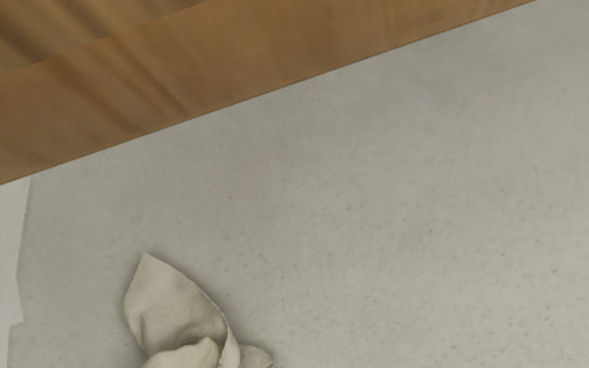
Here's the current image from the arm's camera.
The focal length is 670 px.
Operator: Seen from the camera, which is farther off, the point at (386,150) or the point at (35,151)? Answer in JSON.
Robot: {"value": "point at (386,150)"}
Operator: Compared with the point at (336,213), is the point at (369,23) farther from the camera? Answer in JSON.
Robot: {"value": false}
Operator: Please estimate how far the point at (76,43) lies from the point at (400,236). In inches, please. No need to be exact. Answer in JSON.
Robot: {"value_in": 22}
Operator: Which sits in front relative to the camera, the point at (400,236) or the point at (76,43)? Answer in JSON.
Robot: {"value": "point at (76,43)"}
